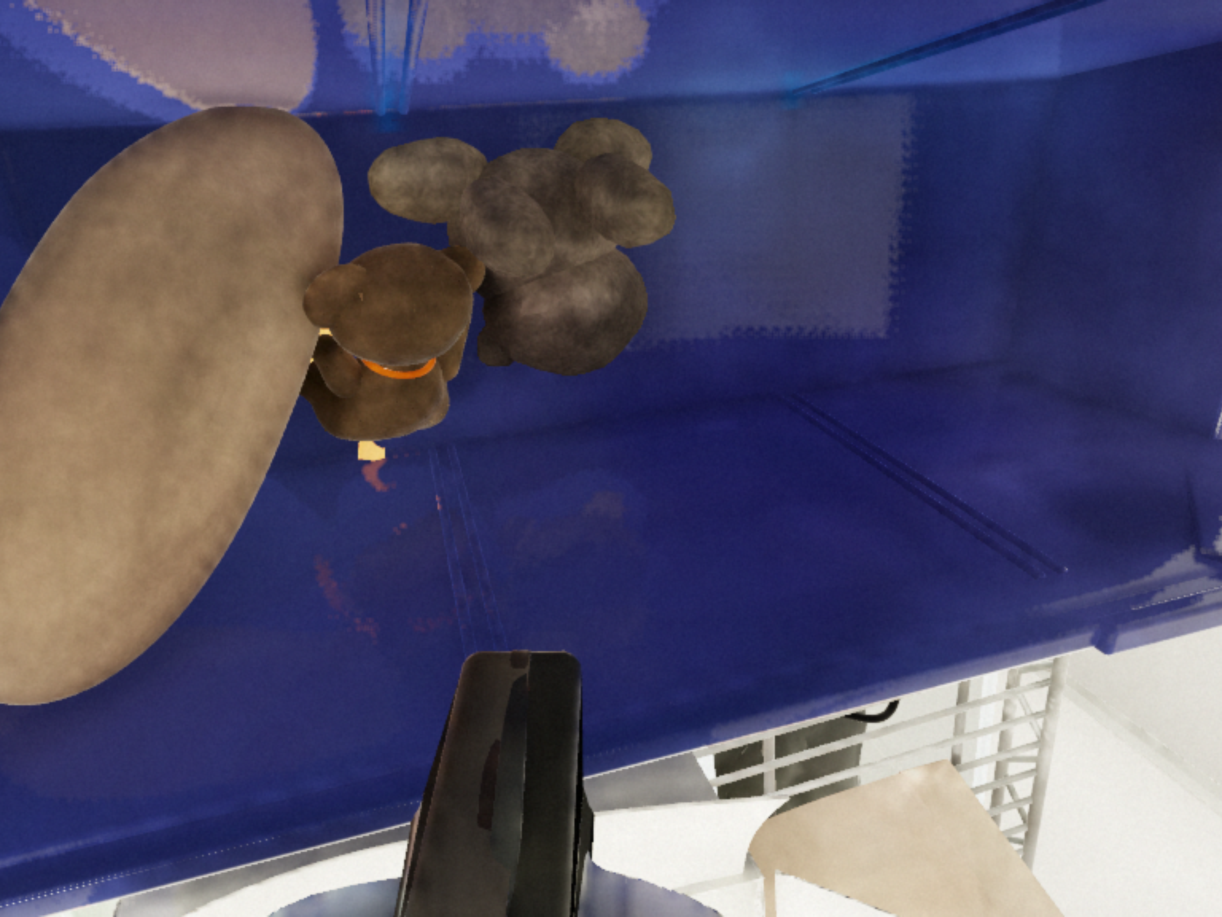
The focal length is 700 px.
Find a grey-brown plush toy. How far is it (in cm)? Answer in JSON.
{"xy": [597, 303], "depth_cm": 18.2}
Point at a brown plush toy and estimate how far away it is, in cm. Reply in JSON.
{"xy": [371, 314], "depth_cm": 15.5}
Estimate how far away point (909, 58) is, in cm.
17.3
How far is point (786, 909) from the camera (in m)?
0.14
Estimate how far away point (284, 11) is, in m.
0.10
